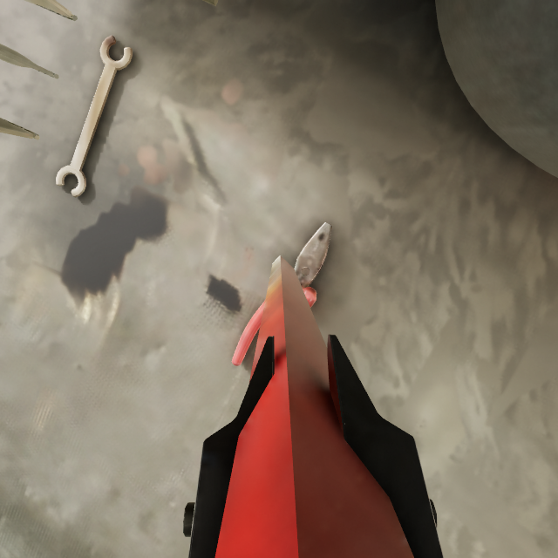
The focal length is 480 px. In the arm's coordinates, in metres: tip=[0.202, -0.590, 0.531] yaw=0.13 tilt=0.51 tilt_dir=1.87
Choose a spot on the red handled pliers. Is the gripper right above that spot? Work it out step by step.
Red handled pliers: pixel (307, 268)
Spot straight below the gripper: (319, 228)
Gap right in the image ~ -0.013 m
Gap up in the image ~ -0.046 m
Image right, in the arm's axes = (cos(yaw), sin(yaw)) = (cos(0.13), sin(0.13)) = (0.992, 0.130)
Image up, in the arm's axes = (-sin(yaw), cos(yaw)) = (-0.130, 0.992)
Move = gap right * image right + gap up * image up = -0.013 * (0.992, 0.130) + (-0.046) * (-0.130, 0.992) = (-0.007, -0.047) m
Target = tip + move = (0.202, -0.590) + (-0.007, -0.047) = (0.195, -0.637) m
Length of the move = sqrt((-0.007)**2 + (-0.047)**2) = 0.048 m
Lined up (within 0.02 m)? 0.048 >= 0.02, so no
